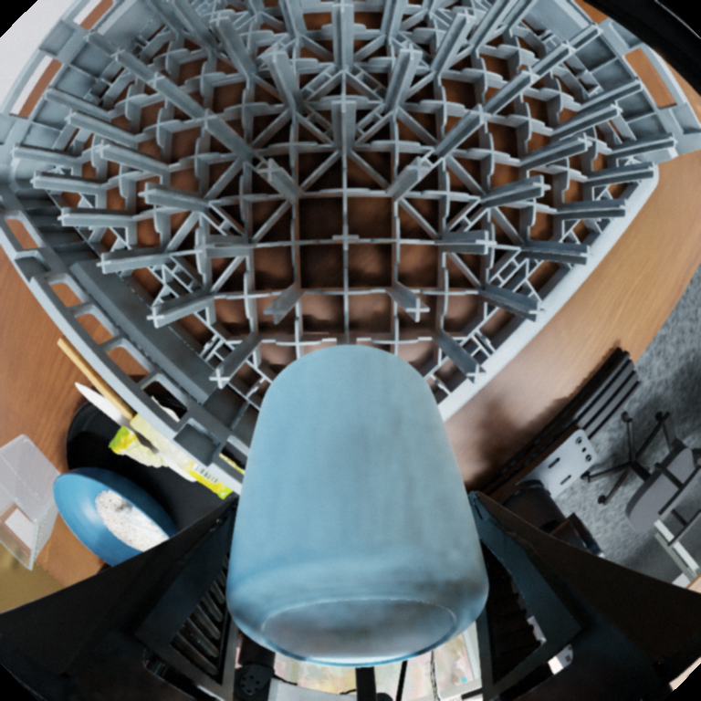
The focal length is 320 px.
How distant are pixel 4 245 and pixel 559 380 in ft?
1.69

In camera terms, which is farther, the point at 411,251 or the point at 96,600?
the point at 411,251

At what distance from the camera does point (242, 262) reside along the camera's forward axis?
0.811ft

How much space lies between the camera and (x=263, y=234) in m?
0.23

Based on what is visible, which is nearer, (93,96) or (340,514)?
(340,514)

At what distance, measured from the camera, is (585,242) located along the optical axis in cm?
23.5

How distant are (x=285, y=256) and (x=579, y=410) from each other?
324 mm

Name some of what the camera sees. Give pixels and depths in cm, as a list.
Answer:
- blue bowl (81, 521): 30.7 cm
- light blue cup (304, 579): 4.2 cm
- grey dishwasher rack (216, 424): 21.8 cm

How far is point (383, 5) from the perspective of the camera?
16.0 cm

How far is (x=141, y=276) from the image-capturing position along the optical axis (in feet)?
0.81

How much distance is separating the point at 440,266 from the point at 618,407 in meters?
0.28

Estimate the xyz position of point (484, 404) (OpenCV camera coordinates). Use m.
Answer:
(0.129, 0.052, 0.291)

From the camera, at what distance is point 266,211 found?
23.5 cm

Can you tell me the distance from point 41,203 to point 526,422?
21.96 inches

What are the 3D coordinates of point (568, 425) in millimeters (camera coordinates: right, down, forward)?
(229, 79, 281)

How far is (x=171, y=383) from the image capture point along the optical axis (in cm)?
21.1

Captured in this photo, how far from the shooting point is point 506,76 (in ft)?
0.64

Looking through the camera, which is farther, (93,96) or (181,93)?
(93,96)
